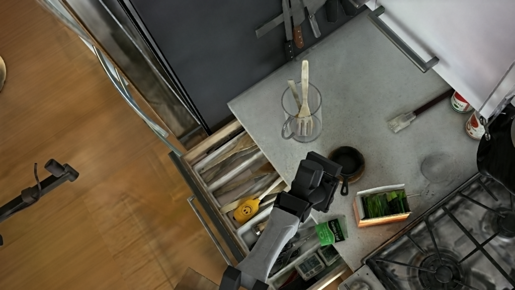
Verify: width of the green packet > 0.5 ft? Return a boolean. false
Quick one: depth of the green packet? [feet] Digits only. 4.2
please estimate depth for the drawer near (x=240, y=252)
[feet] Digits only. 4.4
